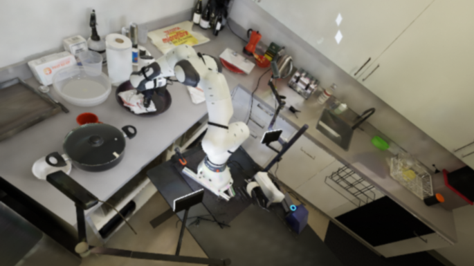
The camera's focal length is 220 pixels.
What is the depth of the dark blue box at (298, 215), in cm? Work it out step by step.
Physical span: about 14.2 cm
Endpoints: (289, 224), (306, 209)
Span in pixels = sqrt((306 - 289)^2 + (224 - 209)^2) = 23 px
Depth = focal length * physical span / span in pixels = 220 * 14.2 / 23 = 135.8 cm
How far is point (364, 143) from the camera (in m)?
2.311
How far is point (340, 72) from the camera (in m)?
2.161
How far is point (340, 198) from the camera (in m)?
2.388
